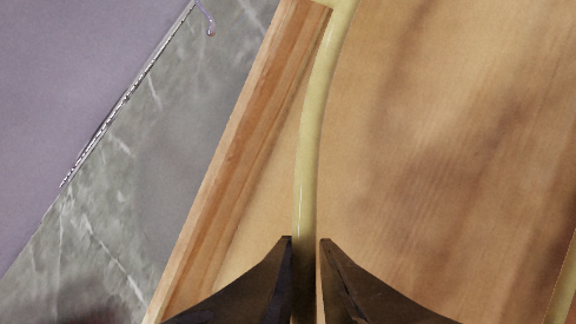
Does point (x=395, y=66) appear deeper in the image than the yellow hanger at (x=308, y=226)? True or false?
True.
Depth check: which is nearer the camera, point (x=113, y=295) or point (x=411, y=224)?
Point (x=411, y=224).
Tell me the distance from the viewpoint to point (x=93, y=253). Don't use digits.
Three hundred six millimetres.
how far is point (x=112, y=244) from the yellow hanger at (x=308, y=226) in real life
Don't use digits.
Two hundred eighty-seven millimetres.
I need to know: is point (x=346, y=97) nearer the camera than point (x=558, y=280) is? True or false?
False.
